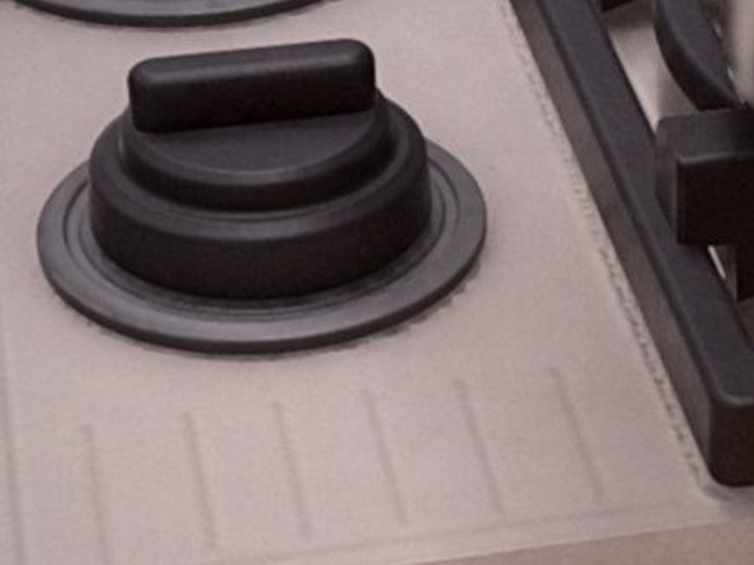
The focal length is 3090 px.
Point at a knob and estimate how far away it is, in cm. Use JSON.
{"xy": [224, 198], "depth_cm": 34.2}
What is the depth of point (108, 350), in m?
0.342
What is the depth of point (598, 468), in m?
0.325
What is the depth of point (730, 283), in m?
0.347
